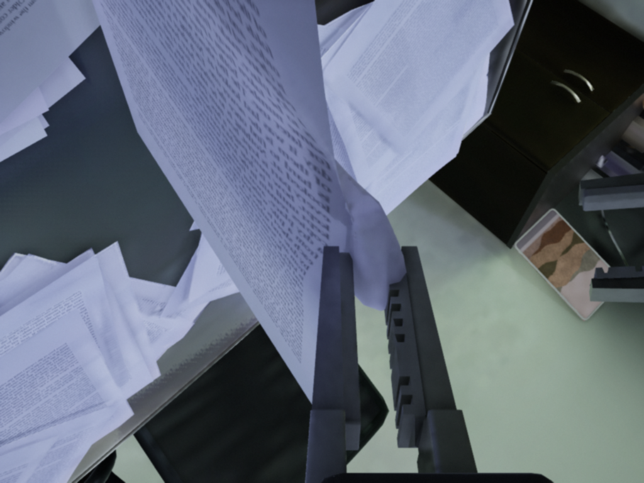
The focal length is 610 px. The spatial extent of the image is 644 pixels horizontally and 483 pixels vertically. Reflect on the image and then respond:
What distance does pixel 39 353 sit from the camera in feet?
1.669

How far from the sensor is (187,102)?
0.212 meters

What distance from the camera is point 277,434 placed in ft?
4.030

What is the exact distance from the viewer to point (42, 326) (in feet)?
1.593

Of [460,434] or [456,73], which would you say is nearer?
[460,434]

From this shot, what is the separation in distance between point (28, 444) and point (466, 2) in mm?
629

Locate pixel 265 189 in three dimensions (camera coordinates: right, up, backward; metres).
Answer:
(-0.017, 0.015, -0.179)

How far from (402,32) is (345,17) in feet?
0.316

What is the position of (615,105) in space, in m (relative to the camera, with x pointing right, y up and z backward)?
(0.866, 0.400, -1.794)

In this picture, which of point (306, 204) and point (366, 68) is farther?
point (366, 68)

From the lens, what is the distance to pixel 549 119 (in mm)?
1777

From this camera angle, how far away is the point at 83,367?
578mm

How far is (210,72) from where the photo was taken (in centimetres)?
16.0

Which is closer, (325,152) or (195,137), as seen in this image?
(325,152)

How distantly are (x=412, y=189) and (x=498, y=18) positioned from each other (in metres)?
0.296

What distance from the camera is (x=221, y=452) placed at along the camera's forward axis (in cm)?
115.1

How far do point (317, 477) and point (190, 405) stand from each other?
43.93 inches

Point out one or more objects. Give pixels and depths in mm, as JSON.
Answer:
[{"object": "white printed sheet", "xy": [10, 149], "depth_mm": 351}]
